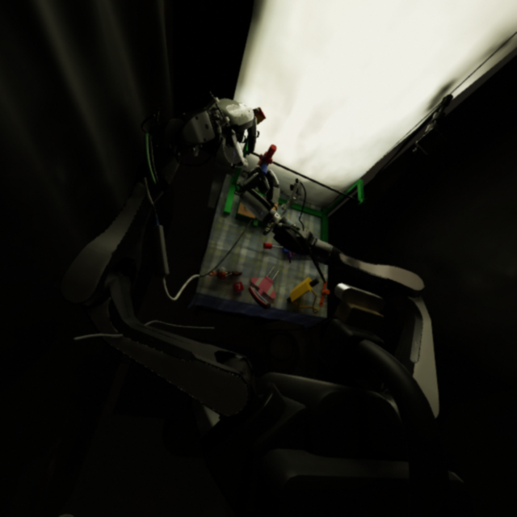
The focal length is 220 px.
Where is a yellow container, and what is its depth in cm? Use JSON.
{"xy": [303, 289], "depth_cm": 75.5}
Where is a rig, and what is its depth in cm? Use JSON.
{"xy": [325, 223], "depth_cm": 99.1}
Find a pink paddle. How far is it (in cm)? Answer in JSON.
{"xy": [262, 282], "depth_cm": 81.3}
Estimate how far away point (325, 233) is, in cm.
97.1
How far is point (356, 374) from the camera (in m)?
0.346
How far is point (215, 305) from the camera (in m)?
0.860
